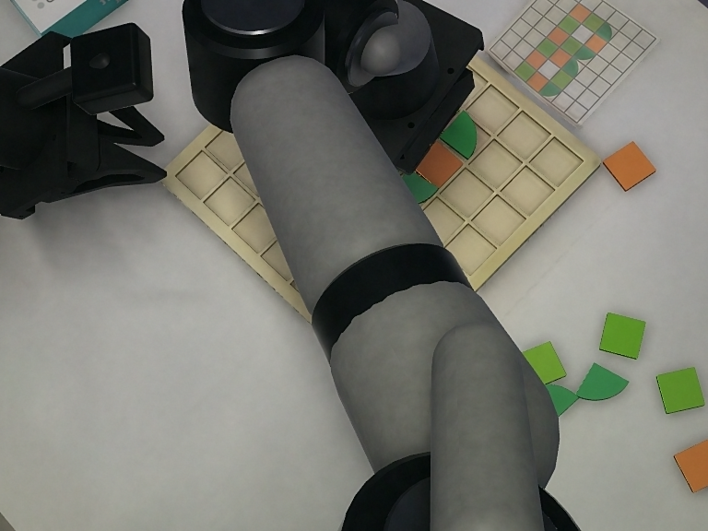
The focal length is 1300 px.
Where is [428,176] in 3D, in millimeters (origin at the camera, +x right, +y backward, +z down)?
(51, -898, -62)

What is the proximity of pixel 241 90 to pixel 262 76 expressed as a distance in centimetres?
1.2

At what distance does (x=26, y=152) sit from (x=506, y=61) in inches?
13.86

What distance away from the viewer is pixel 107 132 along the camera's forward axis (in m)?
0.845

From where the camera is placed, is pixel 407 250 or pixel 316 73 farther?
pixel 316 73

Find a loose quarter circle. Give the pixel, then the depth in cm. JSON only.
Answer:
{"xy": [605, 380], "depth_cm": 85.4}

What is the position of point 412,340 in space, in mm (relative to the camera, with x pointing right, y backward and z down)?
(21, -468, 27)

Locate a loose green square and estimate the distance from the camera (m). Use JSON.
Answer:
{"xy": [613, 338], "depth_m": 0.861}

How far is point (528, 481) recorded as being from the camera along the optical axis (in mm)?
407

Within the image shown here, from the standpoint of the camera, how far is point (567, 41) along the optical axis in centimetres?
92.9

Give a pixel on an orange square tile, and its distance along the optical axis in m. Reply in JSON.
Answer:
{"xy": [626, 161], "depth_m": 0.896}

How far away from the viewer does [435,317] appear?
1.552 feet

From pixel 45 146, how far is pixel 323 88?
27.4 centimetres

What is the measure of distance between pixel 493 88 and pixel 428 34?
0.795ft

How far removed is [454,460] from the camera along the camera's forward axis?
0.411 m

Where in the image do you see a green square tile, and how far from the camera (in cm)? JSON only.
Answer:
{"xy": [687, 390], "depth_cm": 84.8}

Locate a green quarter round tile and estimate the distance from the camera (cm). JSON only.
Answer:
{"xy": [466, 140], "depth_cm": 90.4}

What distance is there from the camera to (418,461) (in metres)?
0.431

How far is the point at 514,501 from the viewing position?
0.396 metres

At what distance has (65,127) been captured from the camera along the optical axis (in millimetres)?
767

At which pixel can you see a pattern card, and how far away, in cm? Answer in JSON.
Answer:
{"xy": [559, 61], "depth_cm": 92.5}
